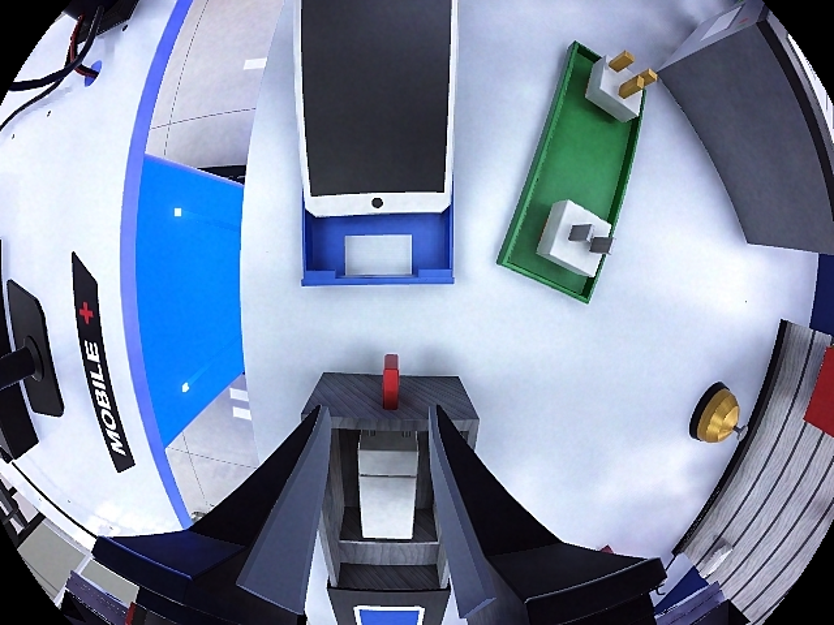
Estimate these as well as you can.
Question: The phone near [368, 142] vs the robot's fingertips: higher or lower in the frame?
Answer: higher

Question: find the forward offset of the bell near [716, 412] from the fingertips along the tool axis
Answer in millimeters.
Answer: 21 mm

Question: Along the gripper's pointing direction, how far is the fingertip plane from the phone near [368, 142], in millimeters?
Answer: 50 mm

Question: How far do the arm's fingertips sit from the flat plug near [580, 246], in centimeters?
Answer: 10.4 cm

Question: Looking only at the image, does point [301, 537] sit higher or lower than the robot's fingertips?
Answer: lower

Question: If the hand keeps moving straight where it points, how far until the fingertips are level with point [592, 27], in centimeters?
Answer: 11.2 cm

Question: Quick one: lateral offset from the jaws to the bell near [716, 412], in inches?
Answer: 9.5 in right

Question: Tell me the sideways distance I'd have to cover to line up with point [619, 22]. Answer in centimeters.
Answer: 14.8 cm right

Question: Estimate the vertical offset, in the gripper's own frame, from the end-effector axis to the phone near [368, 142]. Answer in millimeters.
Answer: 83 mm up

